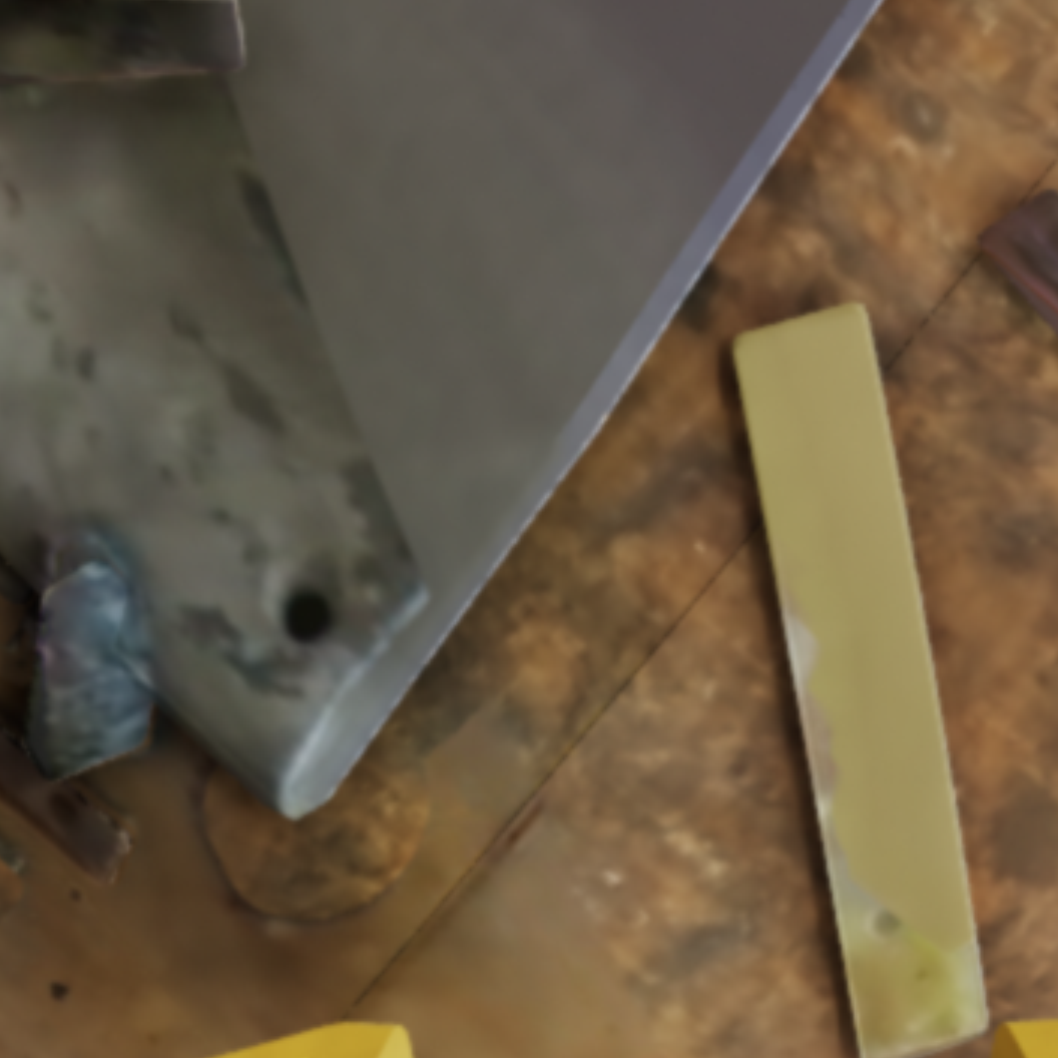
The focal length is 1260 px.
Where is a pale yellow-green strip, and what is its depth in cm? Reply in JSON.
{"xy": [876, 876], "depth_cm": 16.6}
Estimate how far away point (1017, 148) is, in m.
0.174
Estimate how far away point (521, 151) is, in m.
0.156
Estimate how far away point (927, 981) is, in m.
0.166
